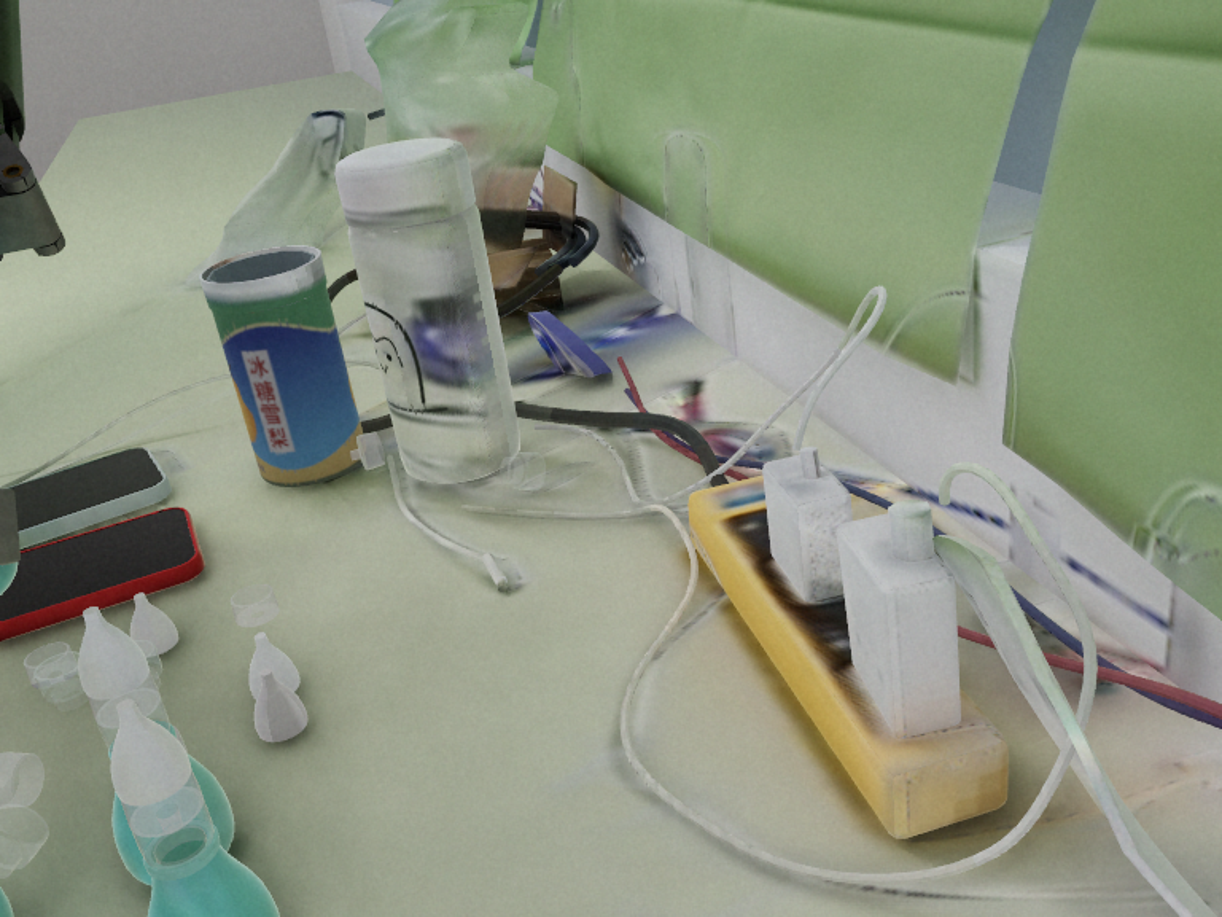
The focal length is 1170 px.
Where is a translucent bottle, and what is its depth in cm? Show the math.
Pixel: (427, 371)
Edges: (413, 224), (461, 482)
Apparent size = √((461 - 413)² + (482 - 224)²) = 262 px
True size ≈ 13.9 cm
Depth = focal length · true size / apparent size = 1170 · 13.9 / 262 = 62.1 cm
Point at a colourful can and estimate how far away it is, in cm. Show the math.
Pixel: (282, 408)
Edges: (273, 315), (315, 483)
Apparent size = √((315 - 273)² + (483 - 315)²) = 173 px
True size ≈ 9.8 cm
Depth = focal length · true size / apparent size = 1170 · 9.8 / 173 = 66.3 cm
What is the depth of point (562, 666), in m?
0.471
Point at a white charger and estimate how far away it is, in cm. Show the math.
Pixel: (891, 631)
Edges: (889, 507), (917, 735)
Apparent size = √((917 - 889)² + (735 - 507)²) = 230 px
True size ≈ 7.3 cm
Depth = focal length · true size / apparent size = 1170 · 7.3 / 230 = 37.1 cm
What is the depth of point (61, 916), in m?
0.384
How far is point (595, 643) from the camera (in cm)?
48.2
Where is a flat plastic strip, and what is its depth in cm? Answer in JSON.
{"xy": [980, 569], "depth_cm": 32.3}
